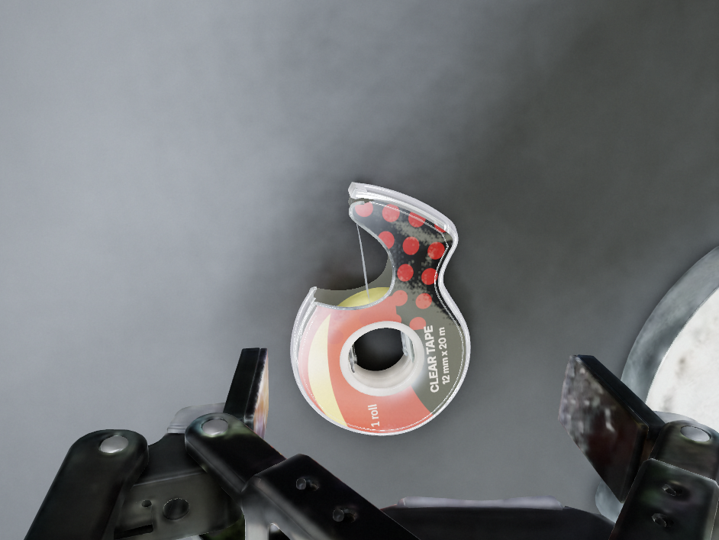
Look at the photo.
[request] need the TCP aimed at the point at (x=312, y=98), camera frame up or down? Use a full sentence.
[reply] From the wrist cam's viewpoint, getting the tool on the point at (x=312, y=98) means going up.
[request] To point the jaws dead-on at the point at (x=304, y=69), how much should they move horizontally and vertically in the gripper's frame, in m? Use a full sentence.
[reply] The planar move that aligns the end effector with the point at (x=304, y=69) is 0.032 metres left and 0.086 metres up.
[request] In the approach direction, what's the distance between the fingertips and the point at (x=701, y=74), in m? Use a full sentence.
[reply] The approach-axis offset between the TCP and the point at (x=701, y=74) is 0.046 metres.
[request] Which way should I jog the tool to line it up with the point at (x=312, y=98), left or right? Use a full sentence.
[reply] From the hand's current position, the point at (x=312, y=98) is to the left.
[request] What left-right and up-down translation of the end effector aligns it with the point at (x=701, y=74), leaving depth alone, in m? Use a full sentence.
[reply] Lining up the fingers on the point at (x=701, y=74) means moving them 0.104 metres right and 0.084 metres up.
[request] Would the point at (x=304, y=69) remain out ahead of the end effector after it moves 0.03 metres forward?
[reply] yes
